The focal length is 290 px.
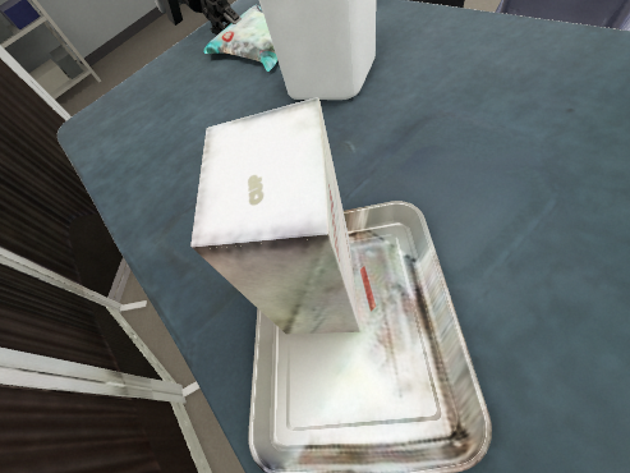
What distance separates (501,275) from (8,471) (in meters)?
0.739

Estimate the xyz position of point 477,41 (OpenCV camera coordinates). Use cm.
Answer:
(24.9, -30.5, 52.1)

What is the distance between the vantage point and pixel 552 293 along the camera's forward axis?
0.969 feet

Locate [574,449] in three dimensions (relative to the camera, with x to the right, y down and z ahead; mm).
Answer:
(190, 159, 232)

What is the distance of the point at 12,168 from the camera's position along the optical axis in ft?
2.878

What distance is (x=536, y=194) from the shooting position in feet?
1.161

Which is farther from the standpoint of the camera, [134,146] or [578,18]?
[578,18]

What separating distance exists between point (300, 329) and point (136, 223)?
34.0cm

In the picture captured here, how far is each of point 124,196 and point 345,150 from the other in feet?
1.274

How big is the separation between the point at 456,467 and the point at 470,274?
0.172 meters

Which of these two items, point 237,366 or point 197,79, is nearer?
point 237,366

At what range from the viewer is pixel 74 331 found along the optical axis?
2.538ft

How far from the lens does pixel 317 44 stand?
0.439 m

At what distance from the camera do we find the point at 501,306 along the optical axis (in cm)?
29.6

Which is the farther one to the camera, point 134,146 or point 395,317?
point 134,146

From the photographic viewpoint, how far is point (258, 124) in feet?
0.671

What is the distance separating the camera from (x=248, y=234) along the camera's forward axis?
155mm
